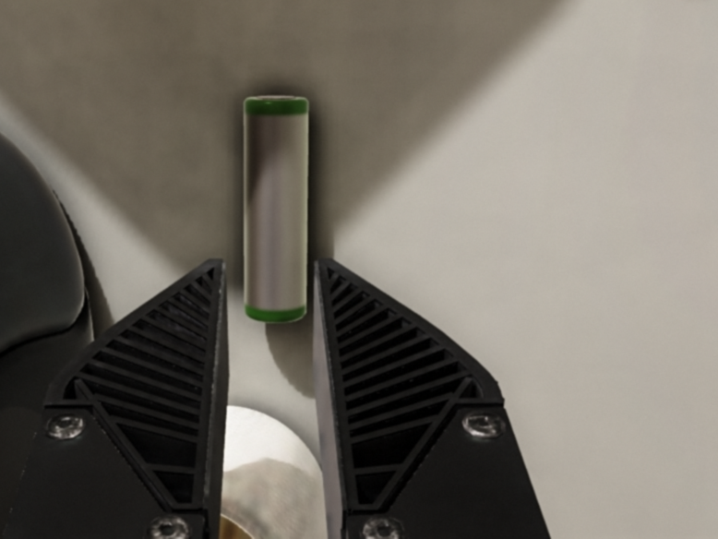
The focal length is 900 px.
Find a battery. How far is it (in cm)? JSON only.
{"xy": [281, 116], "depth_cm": 19.0}
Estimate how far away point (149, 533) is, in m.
0.11
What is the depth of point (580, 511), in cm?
20.4
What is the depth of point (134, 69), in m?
0.21
